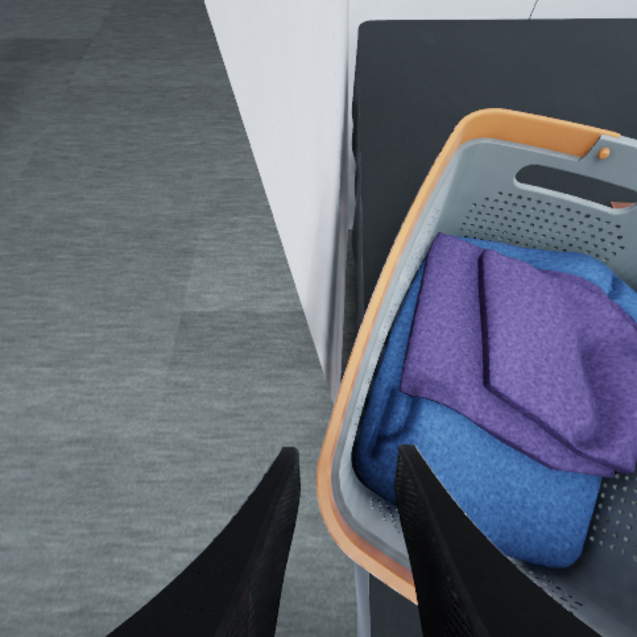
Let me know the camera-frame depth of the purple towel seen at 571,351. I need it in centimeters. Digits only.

26.1

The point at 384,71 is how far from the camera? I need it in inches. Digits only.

24.8

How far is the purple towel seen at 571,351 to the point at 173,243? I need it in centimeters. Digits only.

154.8

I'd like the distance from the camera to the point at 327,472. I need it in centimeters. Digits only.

15.6

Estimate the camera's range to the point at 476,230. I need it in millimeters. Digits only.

370

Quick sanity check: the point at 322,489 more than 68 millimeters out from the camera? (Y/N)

Y

